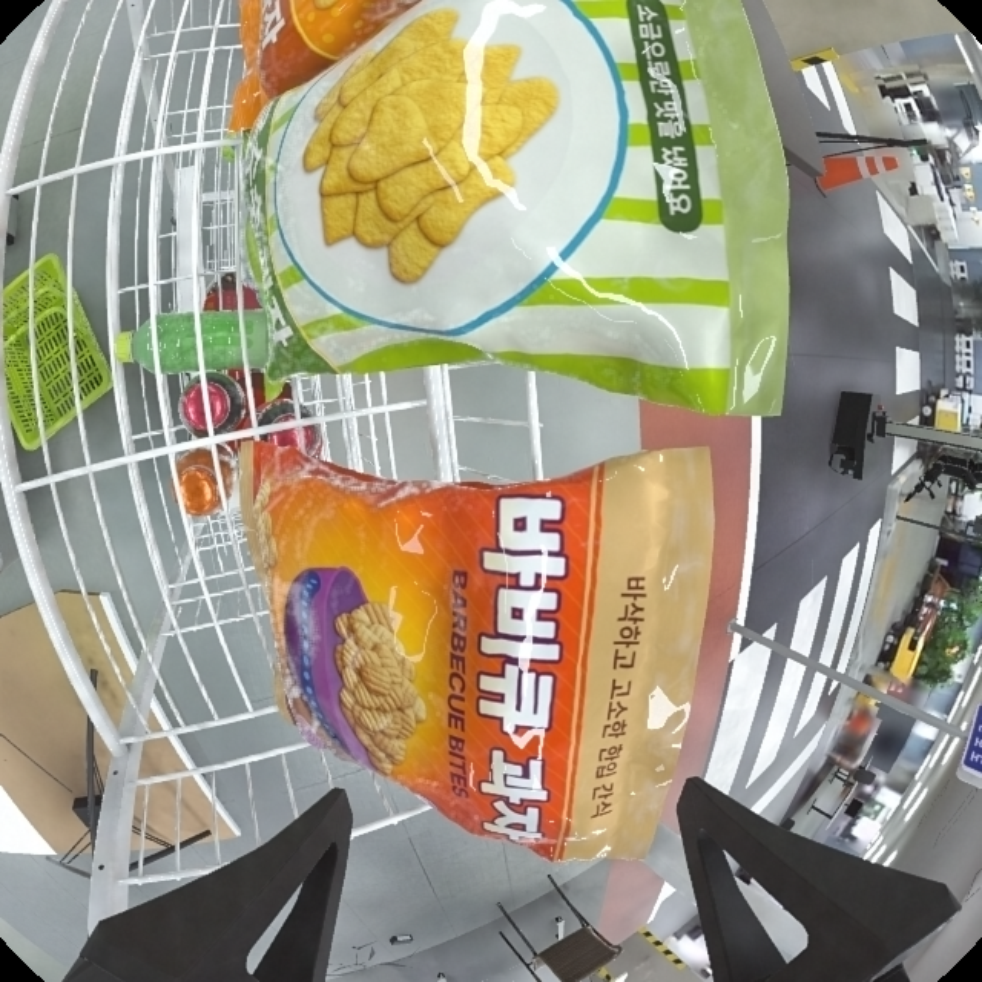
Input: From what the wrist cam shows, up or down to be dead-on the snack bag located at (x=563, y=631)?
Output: up
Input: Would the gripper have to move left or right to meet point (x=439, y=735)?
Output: left
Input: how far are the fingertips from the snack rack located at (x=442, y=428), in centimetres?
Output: 19.5
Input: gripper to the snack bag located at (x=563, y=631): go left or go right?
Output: right
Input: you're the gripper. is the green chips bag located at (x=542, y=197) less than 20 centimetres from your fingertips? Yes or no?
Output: Yes.
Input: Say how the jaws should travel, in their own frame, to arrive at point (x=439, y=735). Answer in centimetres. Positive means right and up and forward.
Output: (-2.4, -1.3, 4.4)
